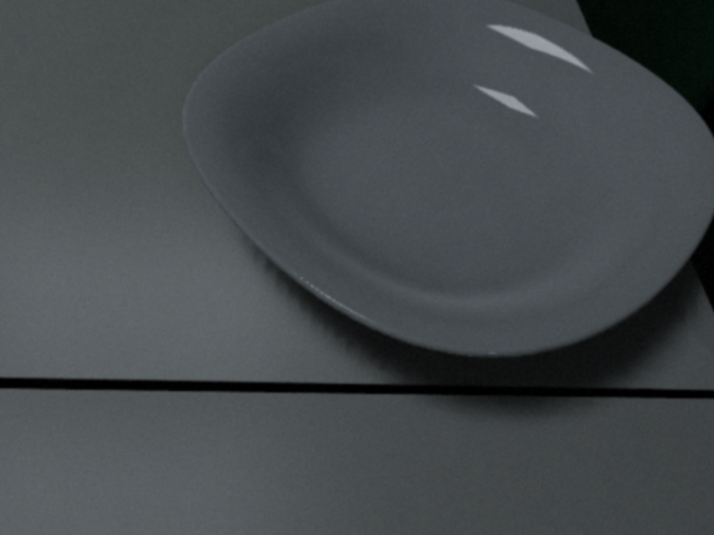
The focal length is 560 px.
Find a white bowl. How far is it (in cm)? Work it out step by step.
Pixel: (369, 199)
Endpoints: (222, 53), (673, 278)
Span in pixels = √((673 - 222)² + (278 - 53)²) = 504 px
Physical span ≈ 21.1 cm
Depth = focal length · physical span / span in pixels = 560 · 21.1 / 504 = 23.4 cm
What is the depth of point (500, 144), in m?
0.285
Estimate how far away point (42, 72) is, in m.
0.310
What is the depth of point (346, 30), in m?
0.292
